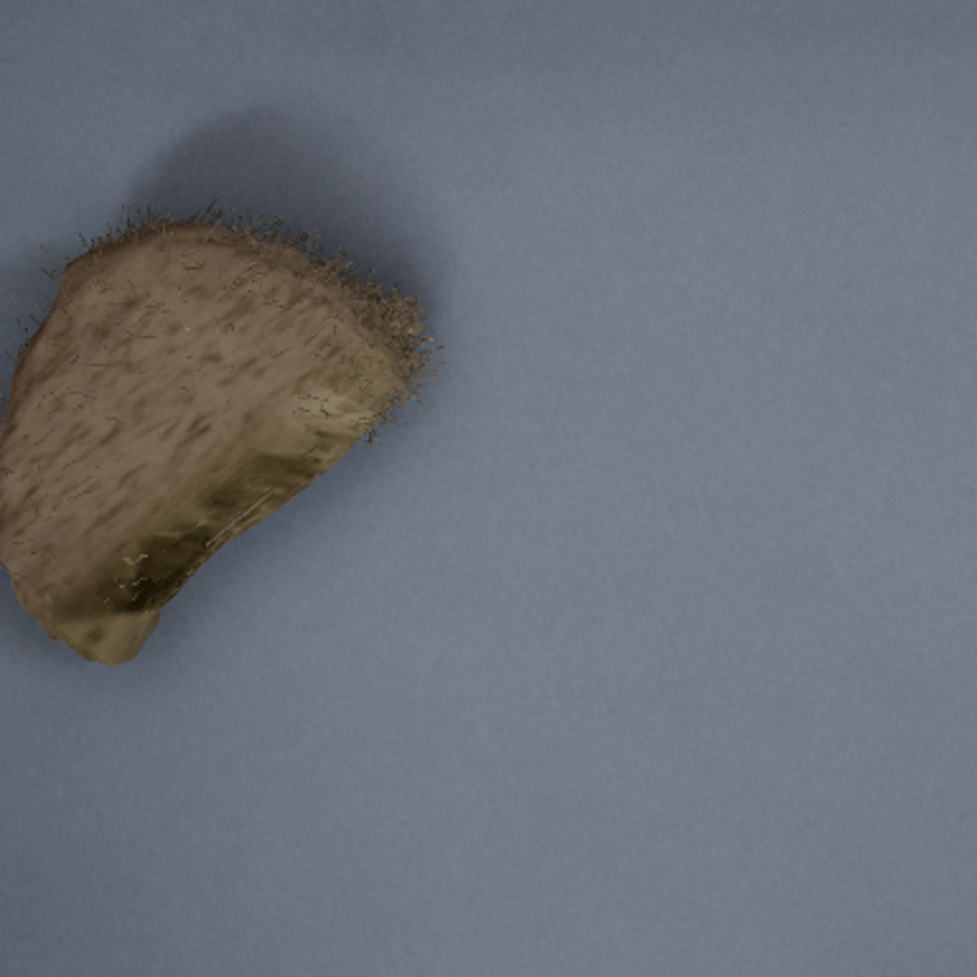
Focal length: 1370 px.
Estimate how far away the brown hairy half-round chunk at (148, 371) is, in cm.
24.8
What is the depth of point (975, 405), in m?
0.297
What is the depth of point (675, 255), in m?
0.292
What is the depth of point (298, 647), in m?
0.286
